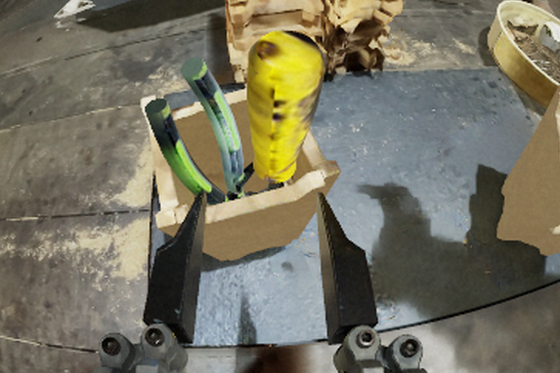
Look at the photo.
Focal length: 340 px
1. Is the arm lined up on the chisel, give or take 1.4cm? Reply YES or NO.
NO.
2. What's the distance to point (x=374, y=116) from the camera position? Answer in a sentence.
That's 42.7cm.
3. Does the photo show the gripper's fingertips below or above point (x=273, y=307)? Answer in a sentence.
The gripper's fingertips appear above point (x=273, y=307) in the photo.
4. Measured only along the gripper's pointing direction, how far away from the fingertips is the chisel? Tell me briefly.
3.5cm along the approach axis.
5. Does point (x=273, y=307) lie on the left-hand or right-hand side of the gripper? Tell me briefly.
From what I can see, right.
